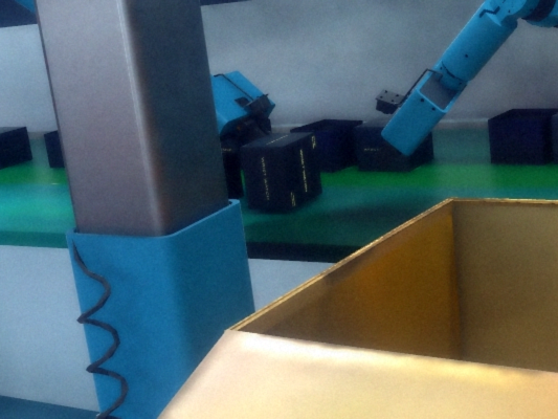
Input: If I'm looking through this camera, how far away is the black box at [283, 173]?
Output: 1.32 m
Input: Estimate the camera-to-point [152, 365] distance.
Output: 0.98 m
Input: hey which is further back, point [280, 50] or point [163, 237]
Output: point [280, 50]
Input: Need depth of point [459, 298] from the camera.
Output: 1.04 m
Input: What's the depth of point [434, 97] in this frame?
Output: 1.13 m
